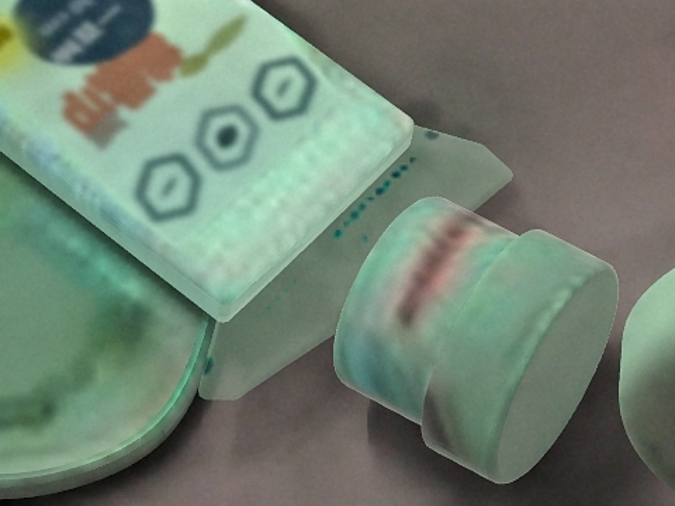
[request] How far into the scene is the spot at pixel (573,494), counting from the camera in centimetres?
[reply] 80.1 centimetres
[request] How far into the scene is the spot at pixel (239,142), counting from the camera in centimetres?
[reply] 82.2 centimetres
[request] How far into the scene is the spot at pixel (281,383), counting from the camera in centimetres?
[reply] 81.4 centimetres
